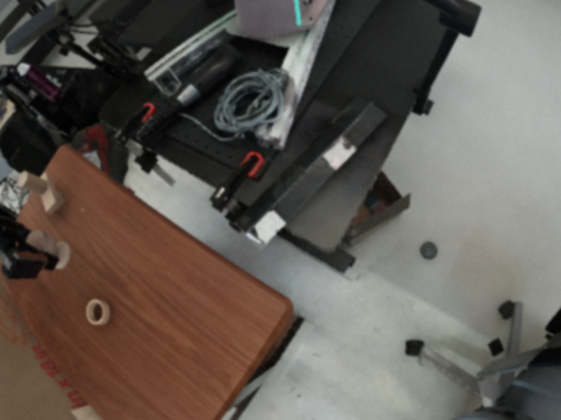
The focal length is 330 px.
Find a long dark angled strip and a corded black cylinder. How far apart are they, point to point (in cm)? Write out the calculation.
Long dark angled strip: at (262, 215), depth ≈ 48.0 cm
Corded black cylinder: at (193, 88), depth ≈ 54.9 cm
Difference across the image ≈ 26.3 cm
Depth difference = 54.9 - 48.0 = 6.9 cm
Straight-line distance = √(difference across the image² + depth difference²) = √(26.3² + 6.9²) = 27.2 cm
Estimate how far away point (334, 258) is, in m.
1.13
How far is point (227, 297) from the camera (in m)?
0.43
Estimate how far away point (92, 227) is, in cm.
51.1
